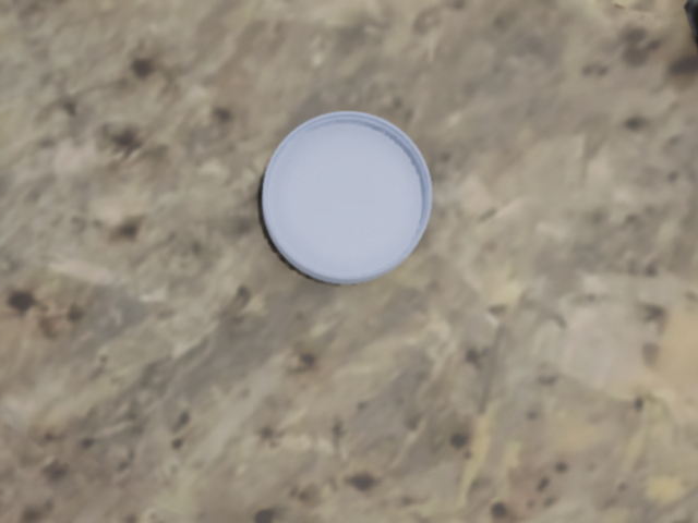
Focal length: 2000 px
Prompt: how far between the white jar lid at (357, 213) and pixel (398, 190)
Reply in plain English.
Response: The distance separating the white jar lid at (357, 213) and pixel (398, 190) is roughly 0.020 m.

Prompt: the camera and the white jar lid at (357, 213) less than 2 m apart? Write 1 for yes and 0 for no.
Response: 1

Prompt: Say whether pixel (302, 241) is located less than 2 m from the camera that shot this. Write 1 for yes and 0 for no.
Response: 1

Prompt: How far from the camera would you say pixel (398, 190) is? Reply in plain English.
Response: Pixel (398, 190) has a depth from the camera of 0.817 m.

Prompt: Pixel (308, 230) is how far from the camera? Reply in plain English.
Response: Measured from the camera, pixel (308, 230) is 0.812 m away.

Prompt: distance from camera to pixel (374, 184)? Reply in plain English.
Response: Seen from the camera, pixel (374, 184) lies at a depth of 0.817 m.

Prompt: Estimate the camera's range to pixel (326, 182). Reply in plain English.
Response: The estimated depth of pixel (326, 182) from the camera is 0.816 m.

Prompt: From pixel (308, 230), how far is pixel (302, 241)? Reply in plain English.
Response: The distance separating pixel (308, 230) and pixel (302, 241) is roughly 0.005 m.

